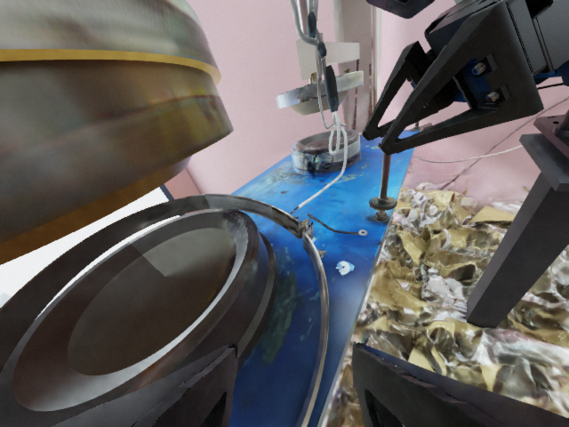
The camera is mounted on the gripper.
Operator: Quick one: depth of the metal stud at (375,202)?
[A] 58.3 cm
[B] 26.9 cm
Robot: [B] 26.9 cm
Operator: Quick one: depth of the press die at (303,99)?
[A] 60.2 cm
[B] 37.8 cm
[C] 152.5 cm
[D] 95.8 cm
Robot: [B] 37.8 cm
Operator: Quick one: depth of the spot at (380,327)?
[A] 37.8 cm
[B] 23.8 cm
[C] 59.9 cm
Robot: [C] 59.9 cm
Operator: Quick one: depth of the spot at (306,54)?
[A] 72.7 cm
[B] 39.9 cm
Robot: [B] 39.9 cm
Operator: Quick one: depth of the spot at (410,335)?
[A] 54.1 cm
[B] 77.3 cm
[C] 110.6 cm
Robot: [A] 54.1 cm
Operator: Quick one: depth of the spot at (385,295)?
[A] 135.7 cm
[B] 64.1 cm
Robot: [B] 64.1 cm
